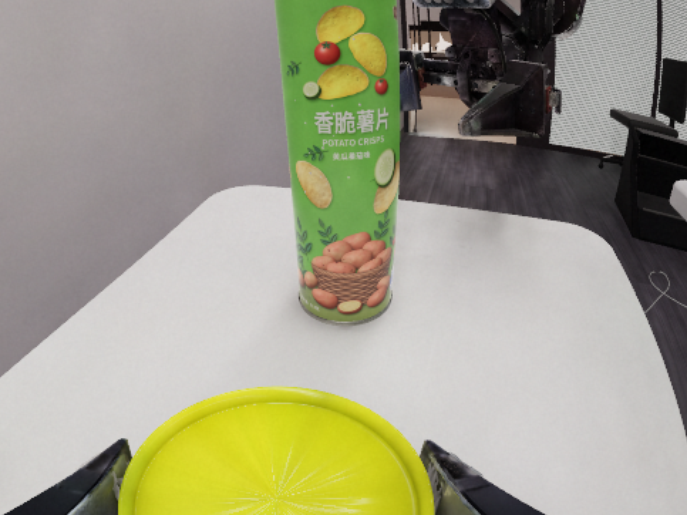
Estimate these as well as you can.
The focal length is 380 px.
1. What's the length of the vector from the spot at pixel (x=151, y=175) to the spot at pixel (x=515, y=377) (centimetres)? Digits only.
73.1
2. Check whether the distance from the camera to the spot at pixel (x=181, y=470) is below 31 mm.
No.
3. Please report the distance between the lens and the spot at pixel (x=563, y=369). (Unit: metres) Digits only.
0.209
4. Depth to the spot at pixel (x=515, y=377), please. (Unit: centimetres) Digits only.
20.7
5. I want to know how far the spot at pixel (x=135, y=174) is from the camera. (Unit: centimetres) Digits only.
64.8
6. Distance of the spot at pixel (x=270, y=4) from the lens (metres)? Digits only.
0.969
